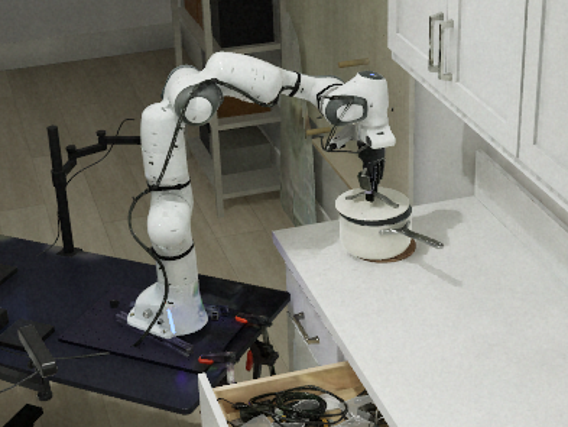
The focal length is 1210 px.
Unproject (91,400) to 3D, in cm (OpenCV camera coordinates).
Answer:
(-69.9, 67.8, 439.3)

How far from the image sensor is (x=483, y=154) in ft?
11.62

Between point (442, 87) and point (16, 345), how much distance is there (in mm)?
1340

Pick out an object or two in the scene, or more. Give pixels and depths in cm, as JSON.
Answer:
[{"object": "white lid", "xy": [396, 206], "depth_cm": 325.1}]

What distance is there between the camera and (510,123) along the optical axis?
261.7 cm

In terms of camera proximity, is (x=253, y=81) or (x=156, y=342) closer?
(x=253, y=81)

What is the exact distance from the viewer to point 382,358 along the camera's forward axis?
2.89 metres

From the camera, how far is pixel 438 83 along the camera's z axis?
297.1 cm

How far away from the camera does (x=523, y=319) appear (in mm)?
3021

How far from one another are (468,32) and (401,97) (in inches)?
52.25

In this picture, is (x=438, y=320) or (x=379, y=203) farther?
(x=379, y=203)

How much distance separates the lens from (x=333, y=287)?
10.477ft

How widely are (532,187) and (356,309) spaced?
24.25 inches

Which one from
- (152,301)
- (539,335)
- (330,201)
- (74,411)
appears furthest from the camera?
(330,201)

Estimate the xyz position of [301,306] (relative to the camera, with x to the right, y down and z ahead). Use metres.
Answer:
(0.049, 0.258, 3.375)

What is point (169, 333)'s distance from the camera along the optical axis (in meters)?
3.24

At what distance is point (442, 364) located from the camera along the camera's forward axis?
9.382ft

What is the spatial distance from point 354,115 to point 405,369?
679mm
